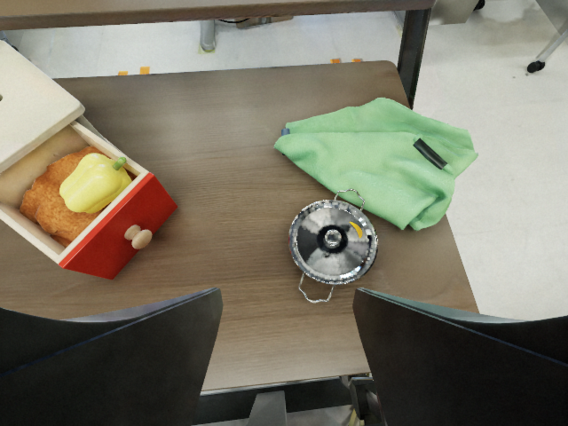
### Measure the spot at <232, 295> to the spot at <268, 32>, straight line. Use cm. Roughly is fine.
162 centimetres.

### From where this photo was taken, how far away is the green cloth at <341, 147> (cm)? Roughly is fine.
39 centimetres.

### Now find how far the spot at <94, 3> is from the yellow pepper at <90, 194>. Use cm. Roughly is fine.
23 centimetres.

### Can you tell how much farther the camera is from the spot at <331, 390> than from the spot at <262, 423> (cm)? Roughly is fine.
28 centimetres.

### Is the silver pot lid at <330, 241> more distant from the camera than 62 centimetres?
No.

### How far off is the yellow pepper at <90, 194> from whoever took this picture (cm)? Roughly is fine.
27 centimetres.

